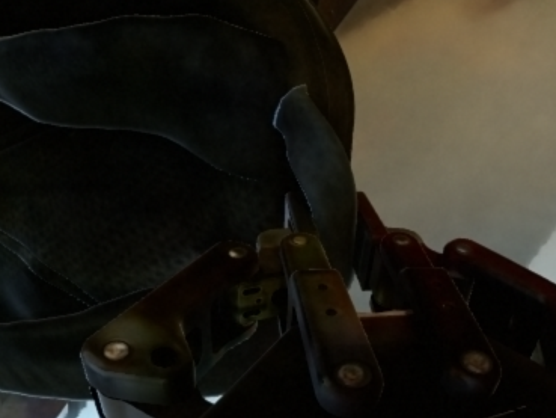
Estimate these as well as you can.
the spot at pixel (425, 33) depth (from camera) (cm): 52
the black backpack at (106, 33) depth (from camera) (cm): 17
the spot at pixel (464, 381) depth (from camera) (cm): 8
